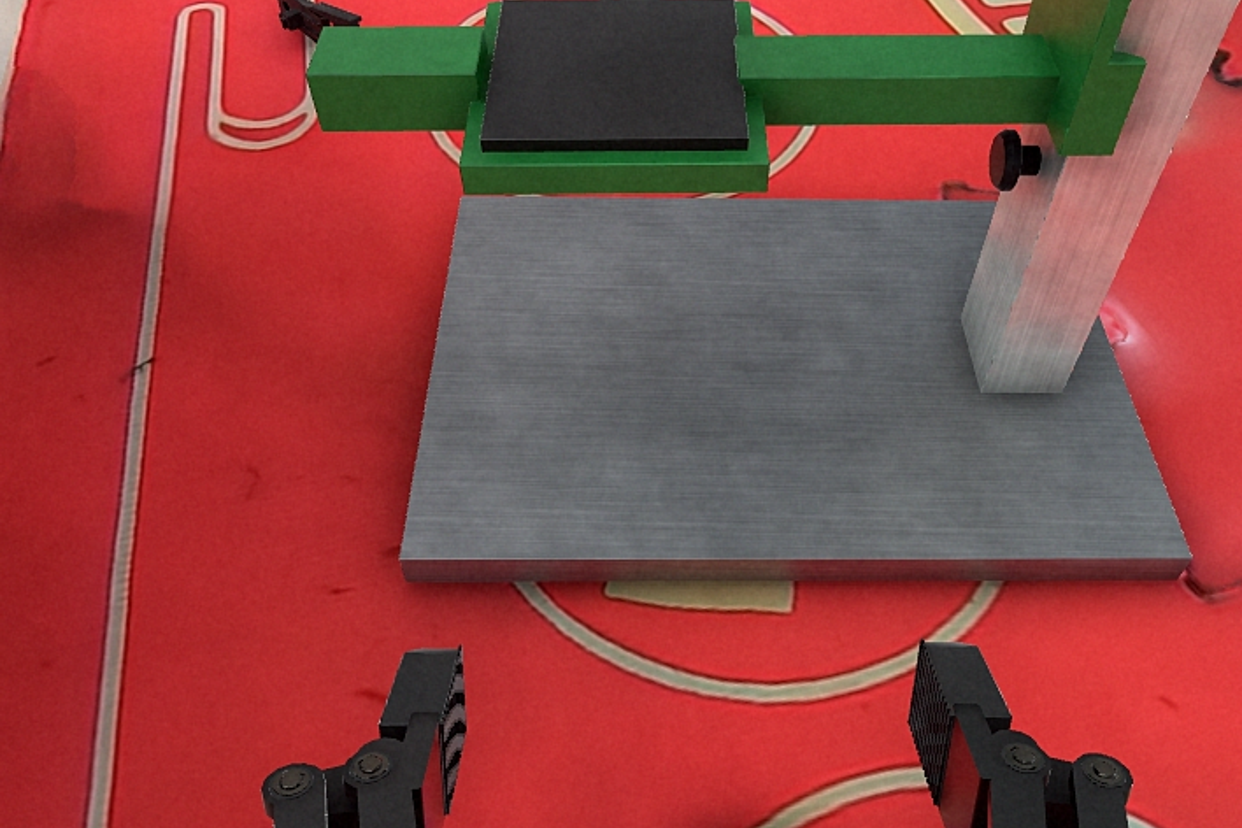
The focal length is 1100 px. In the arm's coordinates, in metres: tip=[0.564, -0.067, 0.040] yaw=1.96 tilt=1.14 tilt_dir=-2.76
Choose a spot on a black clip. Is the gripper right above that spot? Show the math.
Black clip: pixel (313, 23)
Spot straight below the gripper: (677, 821)
Offset right in the image: about -0.125 m
Offset up in the image: about 0.281 m
Image right, in the arm's axes = (cos(yaw), sin(yaw)) = (cos(1.96), sin(1.96)) = (-0.379, 0.925)
Image up, in the arm's axes = (-sin(yaw), cos(yaw)) = (-0.925, -0.379)
Move = offset right * image right + offset up * image up = -0.125 * (-0.379, 0.925) + 0.281 * (-0.925, -0.379) = (-0.213, -0.222) m
New position = tip + move = (0.564, -0.067) + (-0.213, -0.222) = (0.351, -0.289) m
Length of the move = sqrt((-0.213)^2 + (-0.222)^2) = 0.308 m
Lined up (within 0.02 m)? 0.308 >= 0.02, so no
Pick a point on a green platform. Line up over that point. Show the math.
Green platform: pixel (688, 69)
Spot straight below the gripper: (677, 821)
Offset right in the image: about 0.002 m
Offset up in the image: about 0.119 m
Image right, in the arm's axes = (cos(yaw), sin(yaw)) = (cos(1.96), sin(1.96)) = (-0.379, 0.925)
Image up, in the arm's axes = (-sin(yaw), cos(yaw)) = (-0.925, -0.379)
Move = offset right * image right + offset up * image up = 0.002 * (-0.379, 0.925) + 0.119 * (-0.925, -0.379) = (-0.111, -0.043) m
New position = tip + move = (0.564, -0.067) + (-0.111, -0.043) = (0.453, -0.110) m
Length of the move = sqrt((-0.111)^2 + (-0.043)^2) = 0.119 m
Lined up to begin with (within 0.02 m)? 0.119 >= 0.02, so no
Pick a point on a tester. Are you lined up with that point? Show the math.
Tester: pixel (767, 369)
Spot straight below the gripper: (677, 821)
Offset right in the image: about 0.027 m
Offset up in the image: about 0.115 m
Image right, in the arm's axes = (cos(yaw), sin(yaw)) = (cos(1.96), sin(1.96)) = (-0.379, 0.925)
Image up, in the arm's axes = (-sin(yaw), cos(yaw)) = (-0.925, -0.379)
Move = offset right * image right + offset up * image up = 0.027 * (-0.379, 0.925) + 0.115 * (-0.925, -0.379) = (-0.117, -0.019) m
New position = tip + move = (0.564, -0.067) + (-0.117, -0.019) = (0.447, -0.086) m
Length of the move = sqrt((-0.117)^2 + (-0.019)^2) = 0.119 m
Lined up (within 0.02 m)? 0.119 >= 0.02, so no
